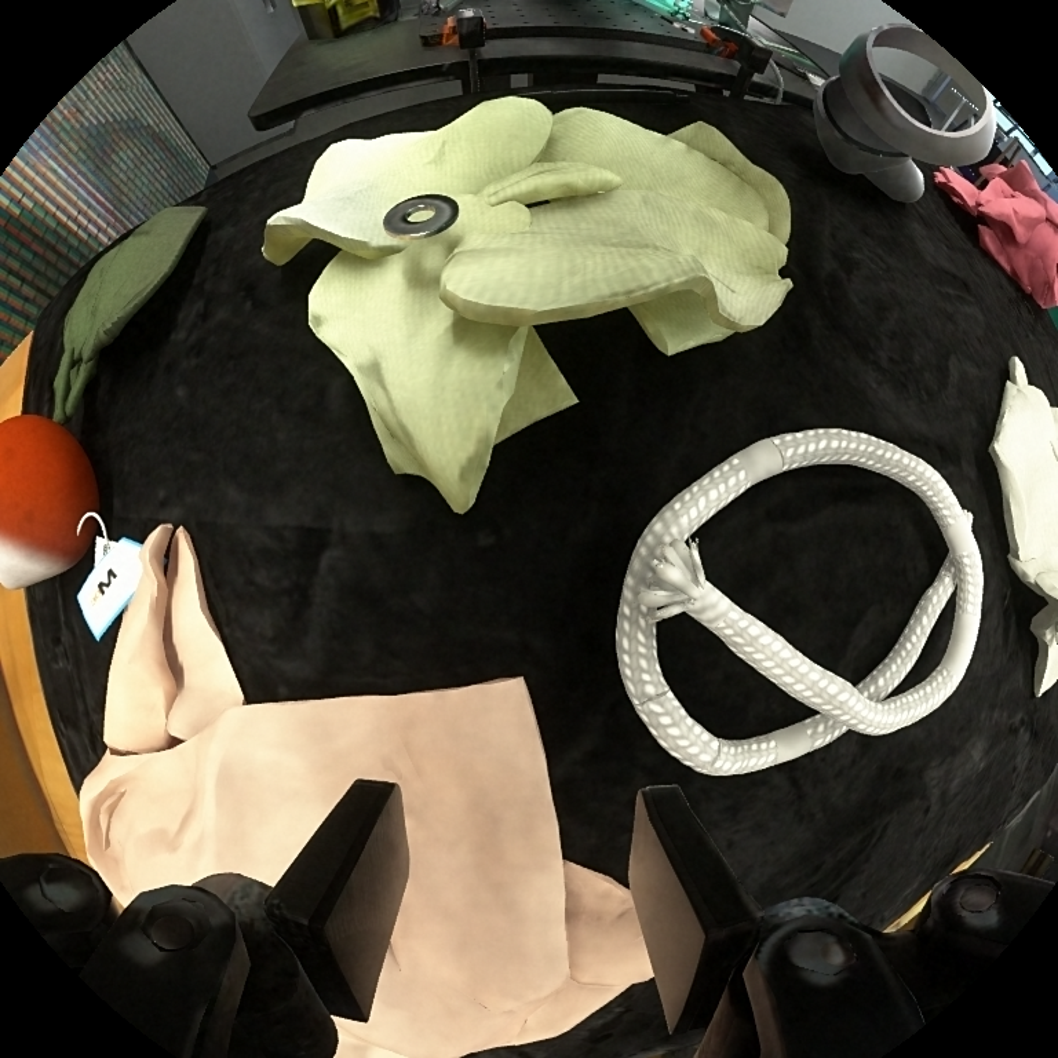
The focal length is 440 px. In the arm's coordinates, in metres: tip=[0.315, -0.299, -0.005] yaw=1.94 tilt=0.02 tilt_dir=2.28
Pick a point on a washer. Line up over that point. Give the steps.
Washer: pixel (411, 230)
Going straight down, the gripper lands at: (518, 728)
Error right in the picture ≈ -0.027 m
Error up in the picture ≈ 0.132 m
Picture right, in the arm's axes = (cos(yaw), sin(yaw)) = (cos(1.94), sin(1.94)) = (-0.361, 0.933)
Picture up, in the arm's axes = (-sin(yaw), cos(yaw)) = (-0.933, -0.361)
Move = error right × picture right + error up × picture up = -0.027 × (-0.361, 0.933) + 0.132 × (-0.933, -0.361) = (-0.113, -0.073) m
New position = tip + move = (0.315, -0.299) + (-0.113, -0.073) = (0.202, -0.372) m
Distance to move = √((-0.113)² + (-0.073)²) = 0.135 m
Lined up before the move (within 0.02 m)? 0.135 ≥ 0.02, so no
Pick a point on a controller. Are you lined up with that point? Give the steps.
Controller: pixel (834, 137)
Going straight down, the gripper lands at: (518, 728)
Error right in the picture ≈ 0.180 m
Error up in the picture ≈ 0.285 m
Picture right, in the arm's axes = (cos(yaw), sin(yaw)) = (cos(1.94), sin(1.94)) = (-0.361, 0.933)
Picture up, in the arm's axes = (-sin(yaw), cos(yaw)) = (-0.933, -0.361)
Move = error right × picture right + error up × picture up = 0.180 × (-0.361, 0.933) + 0.285 × (-0.933, -0.361) = (-0.331, 0.065) m
New position = tip + move = (0.315, -0.299) + (-0.331, 0.065) = (-0.016, -0.234) m
Distance to move = √((-0.331)² + 0.065²) = 0.337 m
Lined up (within 0.02 m)? 0.337 ≥ 0.02, so no
